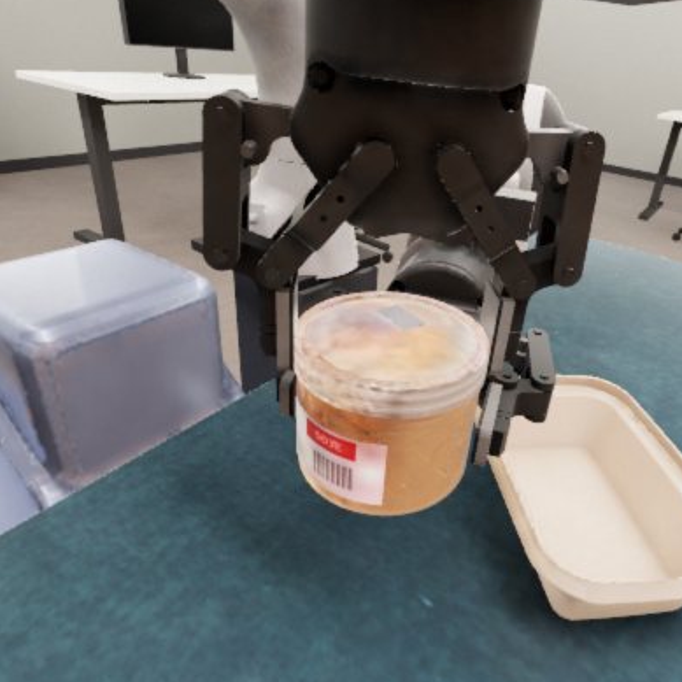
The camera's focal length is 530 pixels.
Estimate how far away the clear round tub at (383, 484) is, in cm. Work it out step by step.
Actual size ≈ 7.4 cm
Edges: (296, 443), (467, 456)
Size in pixels = √((467 - 296)² + (456 - 443)²) = 171 px
Distance from the camera = focal length · actual size / size in pixels = 530 · 7.4 / 171 = 22.9 cm
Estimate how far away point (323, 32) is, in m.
0.15
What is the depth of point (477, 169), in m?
0.19
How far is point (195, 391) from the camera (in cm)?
62.0
